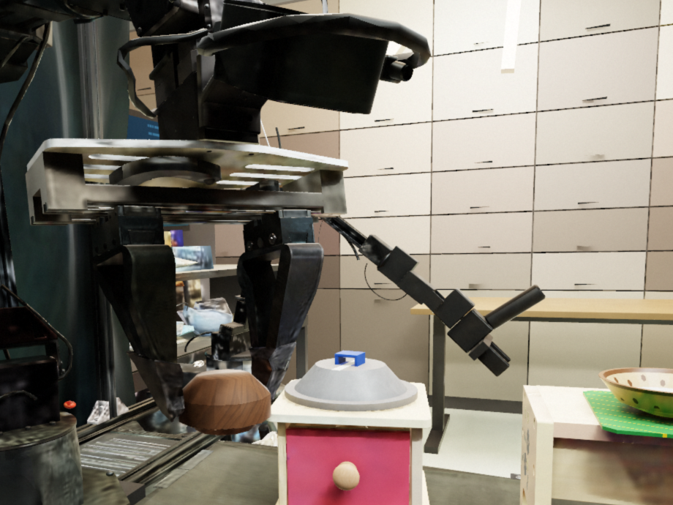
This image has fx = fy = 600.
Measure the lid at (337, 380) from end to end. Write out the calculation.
Physical size ≈ 12.1 cm
Edges: (293, 380), (405, 380)
Apparent size = 405 − 293 = 112 px
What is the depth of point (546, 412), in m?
0.482
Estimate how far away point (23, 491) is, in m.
0.494
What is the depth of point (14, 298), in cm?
54.0
